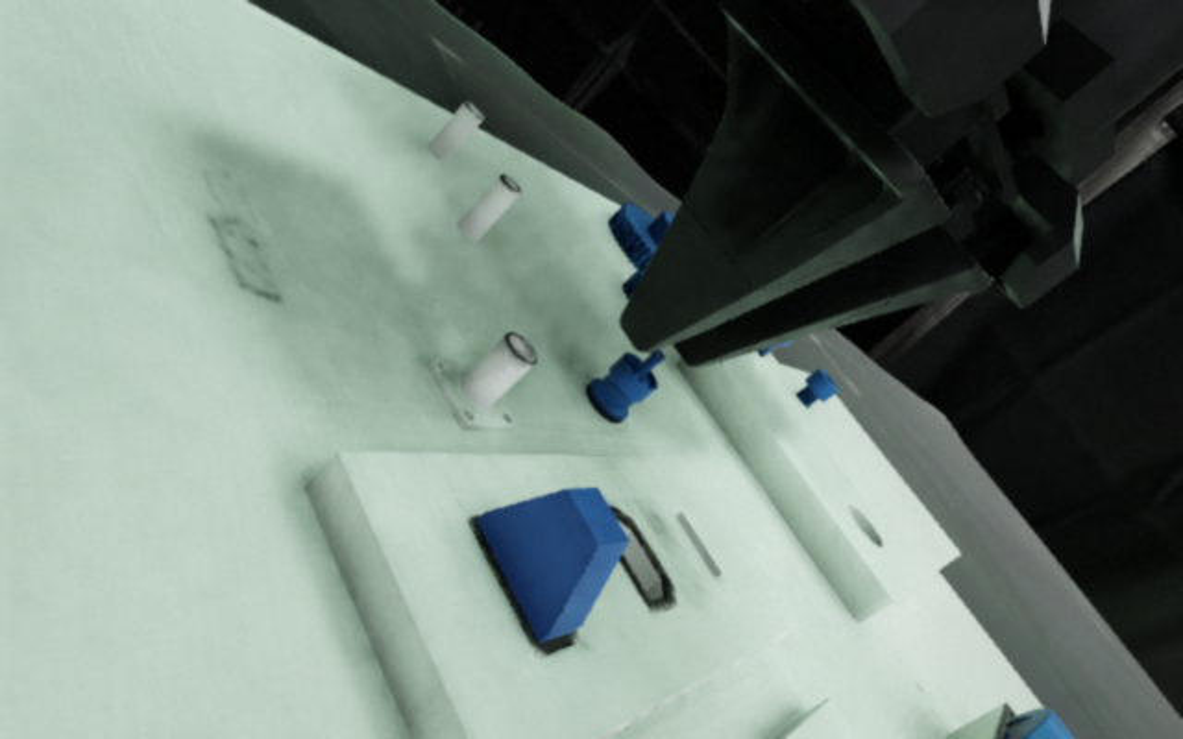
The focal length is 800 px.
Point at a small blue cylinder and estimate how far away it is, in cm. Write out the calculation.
Pixel: (627, 377)
Endpoints: (611, 364), (646, 399)
Span in pixels = √((646 − 611)² + (399 − 364)²) = 49 px
Physical span ≈ 1.3 cm
Depth = focal length × physical span ÷ span in pixels = 800 × 1.3 ÷ 49 = 21.2 cm
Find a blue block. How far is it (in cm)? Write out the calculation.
Pixel: (575, 538)
Endpoints: (508, 582), (620, 524)
Span in pixels = √((620 − 508)² + (582 − 524)²) = 126 px
Physical span ≈ 1.9 cm
Depth = focal length × physical span ÷ span in pixels = 800 × 1.9 ÷ 126 = 12.1 cm
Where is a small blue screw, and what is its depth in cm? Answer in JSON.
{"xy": [823, 383], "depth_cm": 32.8}
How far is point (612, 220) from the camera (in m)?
0.353
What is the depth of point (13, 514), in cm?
8.3
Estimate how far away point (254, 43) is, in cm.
20.7
